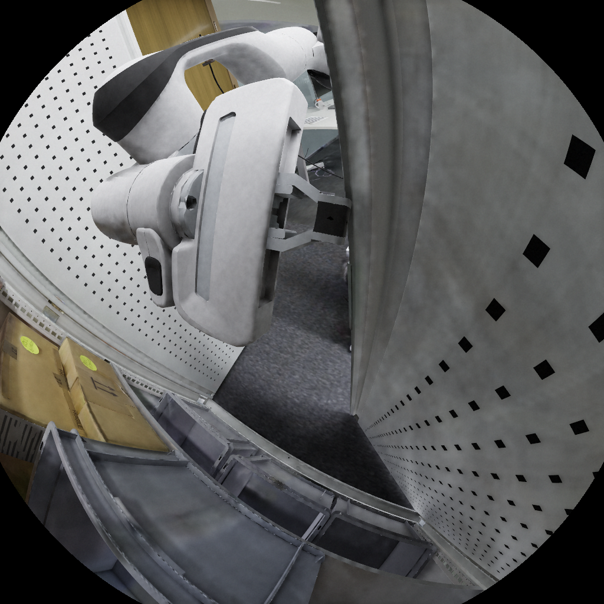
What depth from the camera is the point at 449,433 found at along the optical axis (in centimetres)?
17.1

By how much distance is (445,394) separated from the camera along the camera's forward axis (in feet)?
0.512

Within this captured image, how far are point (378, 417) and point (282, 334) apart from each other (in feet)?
3.192

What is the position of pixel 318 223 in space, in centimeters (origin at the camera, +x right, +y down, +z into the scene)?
(1.0, -4.7, 13.5)

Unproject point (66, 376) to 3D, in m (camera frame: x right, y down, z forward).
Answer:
(-0.584, 0.183, 0.352)

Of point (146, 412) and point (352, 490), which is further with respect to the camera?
point (352, 490)

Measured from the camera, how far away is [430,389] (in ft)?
0.582

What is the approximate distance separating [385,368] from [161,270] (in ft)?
0.860

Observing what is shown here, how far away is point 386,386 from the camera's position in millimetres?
301

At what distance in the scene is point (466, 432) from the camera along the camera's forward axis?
5.52 inches

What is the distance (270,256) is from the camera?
173 millimetres

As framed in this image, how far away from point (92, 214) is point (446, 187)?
0.313 meters

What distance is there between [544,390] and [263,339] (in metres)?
1.380

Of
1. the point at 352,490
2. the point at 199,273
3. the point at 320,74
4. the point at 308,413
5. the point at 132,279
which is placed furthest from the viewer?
the point at 308,413

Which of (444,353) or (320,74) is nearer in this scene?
(444,353)

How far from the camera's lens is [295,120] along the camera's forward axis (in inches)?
5.04

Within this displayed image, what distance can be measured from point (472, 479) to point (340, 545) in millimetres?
1005

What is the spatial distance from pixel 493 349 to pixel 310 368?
118.9 centimetres

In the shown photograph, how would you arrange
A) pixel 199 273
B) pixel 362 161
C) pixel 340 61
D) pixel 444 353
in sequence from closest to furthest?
pixel 340 61 < pixel 362 161 < pixel 444 353 < pixel 199 273

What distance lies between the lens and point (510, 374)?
0.083m

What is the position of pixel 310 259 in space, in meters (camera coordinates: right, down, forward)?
(0.062, -0.310, 1.686)

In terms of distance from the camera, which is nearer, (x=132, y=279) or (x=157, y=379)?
(x=132, y=279)

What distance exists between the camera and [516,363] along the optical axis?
77 mm
